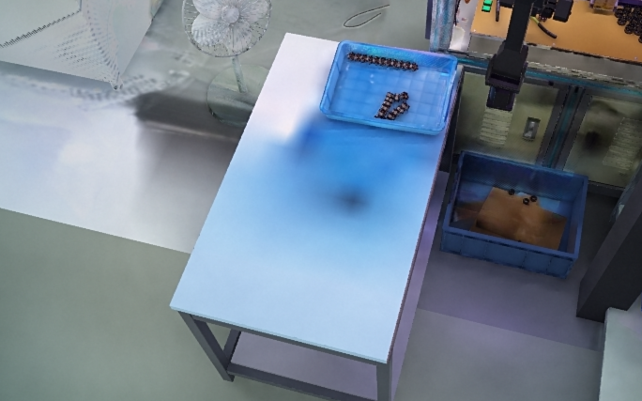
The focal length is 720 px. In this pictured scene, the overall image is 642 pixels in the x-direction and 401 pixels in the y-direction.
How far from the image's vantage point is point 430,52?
223.6 cm

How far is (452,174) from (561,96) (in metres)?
0.67

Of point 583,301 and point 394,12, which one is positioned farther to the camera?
point 394,12

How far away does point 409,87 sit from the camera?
223.4cm

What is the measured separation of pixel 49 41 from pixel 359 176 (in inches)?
63.26

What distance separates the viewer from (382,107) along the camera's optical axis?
7.131 ft

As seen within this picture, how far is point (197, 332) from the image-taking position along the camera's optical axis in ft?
6.92

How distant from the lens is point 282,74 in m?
2.30

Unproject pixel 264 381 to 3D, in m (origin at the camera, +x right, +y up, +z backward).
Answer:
(-0.187, -0.601, -2.399)

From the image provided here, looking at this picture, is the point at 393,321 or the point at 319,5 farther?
the point at 319,5

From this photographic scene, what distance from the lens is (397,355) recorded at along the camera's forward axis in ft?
7.80

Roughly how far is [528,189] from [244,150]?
1.22 m

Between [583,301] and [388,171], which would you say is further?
[583,301]

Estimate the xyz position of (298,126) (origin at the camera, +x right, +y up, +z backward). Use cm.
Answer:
(-6.9, 22.6, -219.4)

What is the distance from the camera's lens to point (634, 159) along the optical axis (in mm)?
2470

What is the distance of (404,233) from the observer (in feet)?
6.50

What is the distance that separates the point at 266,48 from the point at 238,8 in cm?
62.8
